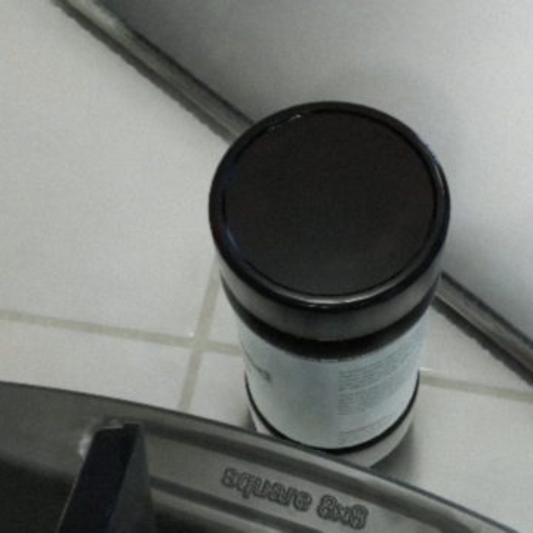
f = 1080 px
Distance the end effector must still advance to draw level with the spot at pixel (171, 261)? No need to be exact. Use a full sentence. Projected onto the approach axis, the distance from the fingertips to the spot at pixel (171, 261) comes to 0.14 meters.
In which lateral direction, left or right, does the spot at pixel (518, 55) sit relative to the gripper? Use a full sentence. In this image, the spot at pixel (518, 55) sits on the gripper's right.
L/R offset to the spot at pixel (175, 518) from the tips? No need to be exact. Use a full sentence. Measured left/right from the fingertips, the spot at pixel (175, 518) sits 0.04 meters to the left.
Does the end effector have to travel left to line up with the spot at pixel (171, 261)? Yes
Distance from the jaw tips to the spot at pixel (518, 55) along the approach axis? No need to be exact. Use a full sentence. The forward offset of the spot at pixel (518, 55) from the gripper's fingertips along the approach axis is 0.16 meters.
